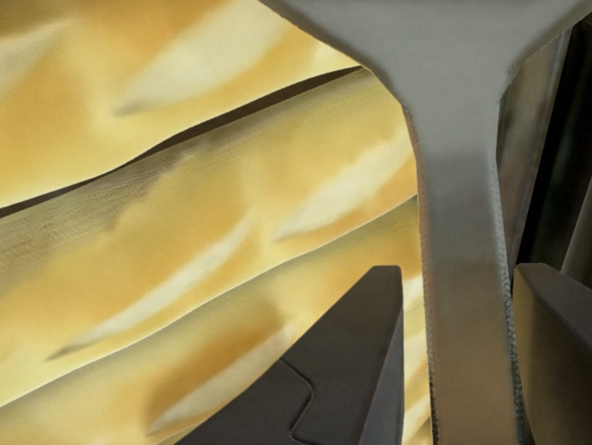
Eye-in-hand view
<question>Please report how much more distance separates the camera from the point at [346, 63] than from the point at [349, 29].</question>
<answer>About 0.174 metres further away.</answer>
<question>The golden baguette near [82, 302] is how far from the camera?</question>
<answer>The camera is 0.278 metres from the golden baguette near [82, 302].</answer>
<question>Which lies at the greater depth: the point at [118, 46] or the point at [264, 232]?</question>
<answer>That would be the point at [264, 232].</answer>
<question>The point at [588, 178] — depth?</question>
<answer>About 0.496 metres from the camera.</answer>
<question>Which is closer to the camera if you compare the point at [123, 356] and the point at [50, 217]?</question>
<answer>That's the point at [50, 217].</answer>
